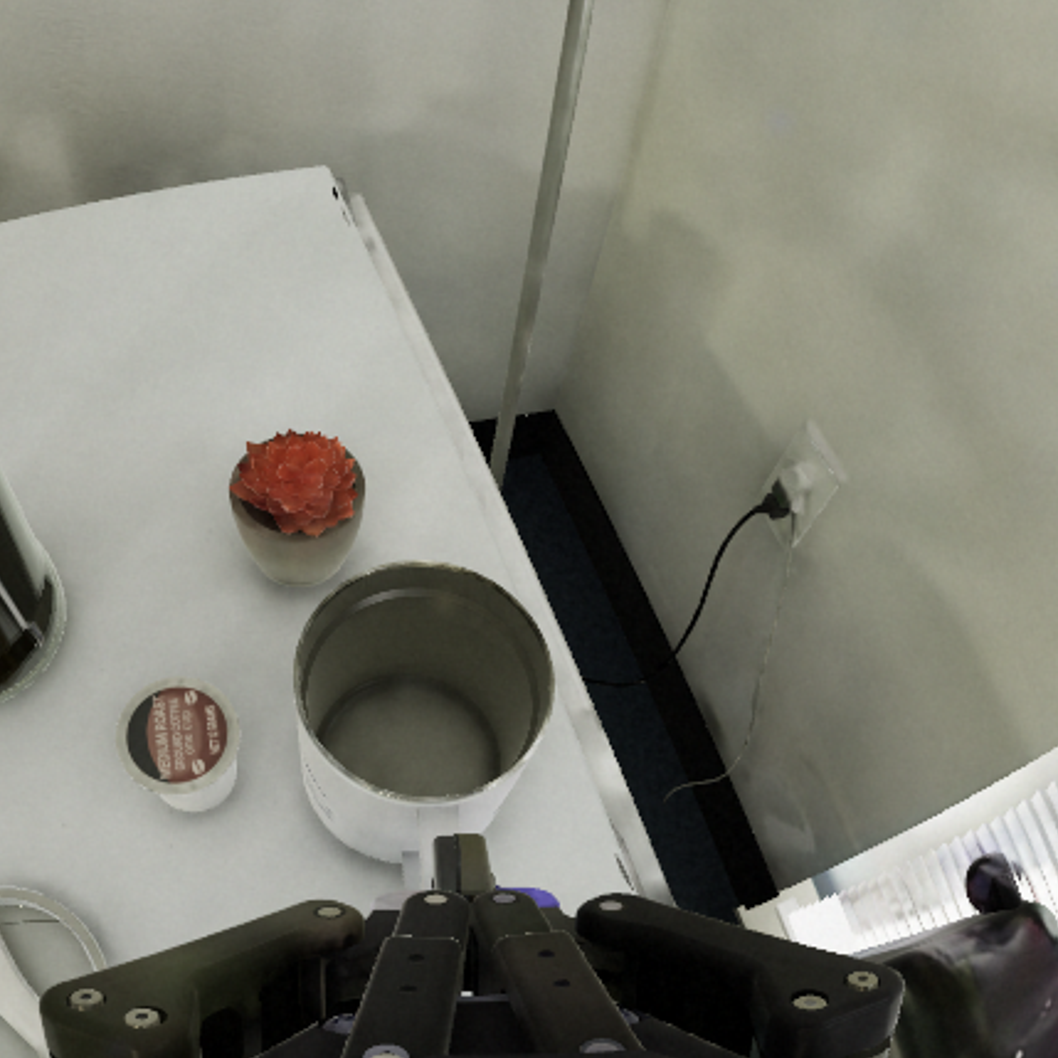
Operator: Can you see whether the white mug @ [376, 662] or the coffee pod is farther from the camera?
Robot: the white mug
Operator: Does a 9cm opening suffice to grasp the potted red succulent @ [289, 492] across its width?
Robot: yes
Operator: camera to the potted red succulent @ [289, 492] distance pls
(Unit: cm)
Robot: 36.1cm
